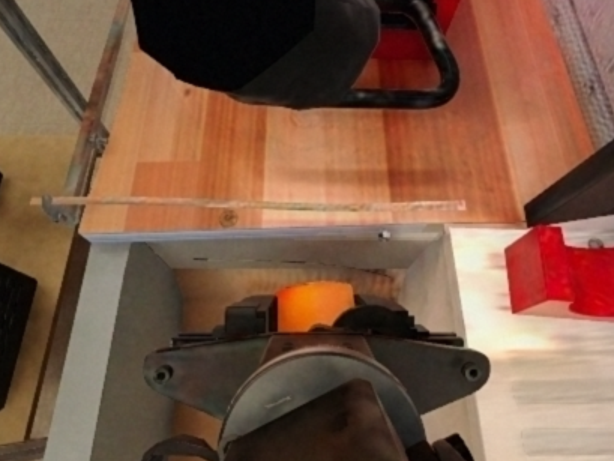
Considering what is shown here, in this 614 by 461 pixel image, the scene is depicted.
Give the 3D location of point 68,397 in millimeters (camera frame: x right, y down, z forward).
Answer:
(-98, 68, 165)

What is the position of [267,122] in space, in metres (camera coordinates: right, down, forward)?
(-0.020, -0.056, 0.206)

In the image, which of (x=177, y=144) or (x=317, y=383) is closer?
(x=317, y=383)

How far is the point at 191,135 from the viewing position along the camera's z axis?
0.202 meters

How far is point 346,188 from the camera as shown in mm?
192

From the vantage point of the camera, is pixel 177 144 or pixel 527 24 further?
pixel 527 24

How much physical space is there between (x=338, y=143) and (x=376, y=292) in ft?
0.376

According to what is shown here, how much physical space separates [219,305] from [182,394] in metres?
0.157

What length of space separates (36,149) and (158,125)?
1.758ft

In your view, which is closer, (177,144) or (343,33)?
(343,33)

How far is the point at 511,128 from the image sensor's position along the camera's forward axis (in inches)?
8.19

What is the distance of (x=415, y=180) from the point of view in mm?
194

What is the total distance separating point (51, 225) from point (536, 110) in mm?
602

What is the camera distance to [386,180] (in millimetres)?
194

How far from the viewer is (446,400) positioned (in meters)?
0.117

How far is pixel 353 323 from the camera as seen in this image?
12.6 centimetres

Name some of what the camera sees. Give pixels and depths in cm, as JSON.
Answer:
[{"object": "red arch shaped block", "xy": [602, 283], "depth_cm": 16.5}]

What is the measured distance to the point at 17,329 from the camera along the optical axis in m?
0.493
